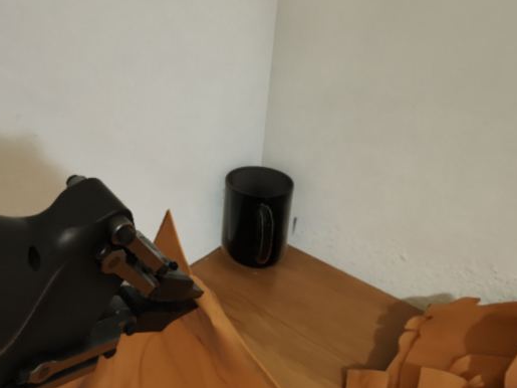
Q: how long is the black mug at pixel (252, 203)
Round it.
A: around 0.13 metres
Q: I'm about to grab the black mug at pixel (252, 203). How wide is it? Round it.
A: around 0.08 metres
